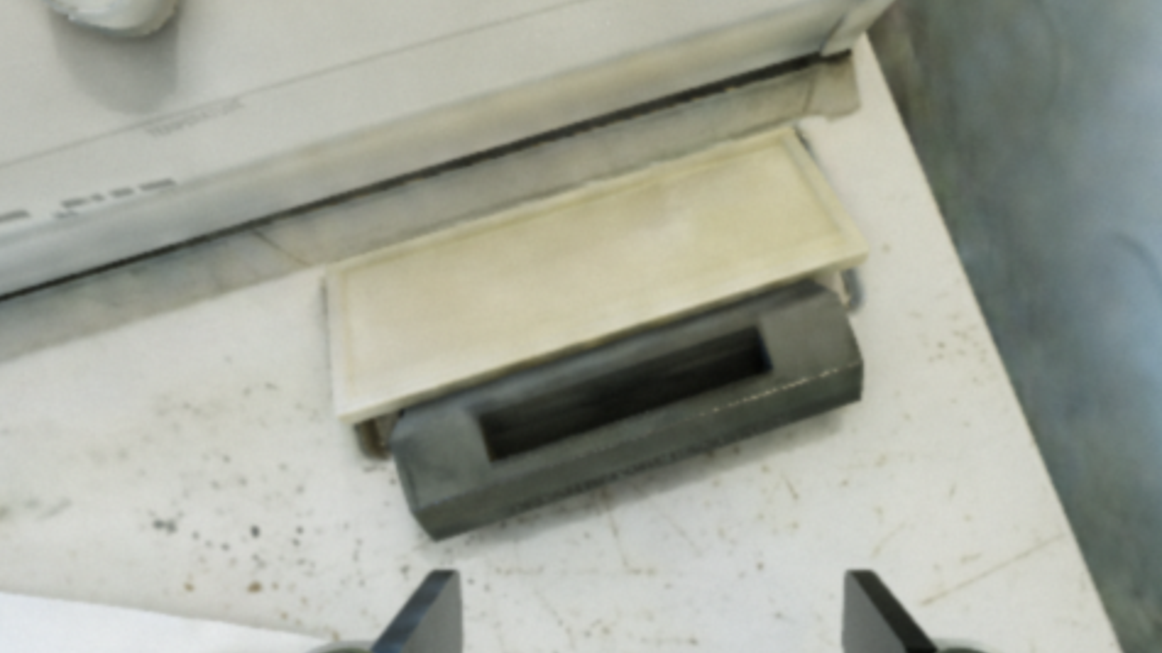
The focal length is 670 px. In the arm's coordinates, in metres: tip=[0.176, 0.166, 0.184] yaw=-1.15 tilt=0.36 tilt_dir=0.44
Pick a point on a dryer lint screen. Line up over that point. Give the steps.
Dryer lint screen: at (659, 370)
Where the gripper would land: (653, 562)
Error right in the image ~ 0.002 m
Error up in the image ~ 0.074 m
Image right, in the arm's axes = (cos(yaw), sin(yaw)) = (cos(-1.15), sin(-1.15)) = (0.408, -0.913)
Image up, in the arm's axes = (-sin(yaw), cos(yaw)) = (0.913, 0.408)
Move = error right * image right + error up * image up = 0.002 * (0.408, -0.913) + 0.074 * (0.913, 0.408) = (0.068, 0.028) m
Goal = tip + move = (0.176, 0.166) + (0.068, 0.028) = (0.244, 0.194) m
Distance to move = sqrt(0.068**2 + 0.028**2) = 0.074 m
Lined up already (within 0.02 m)? 0.074 >= 0.02, so no
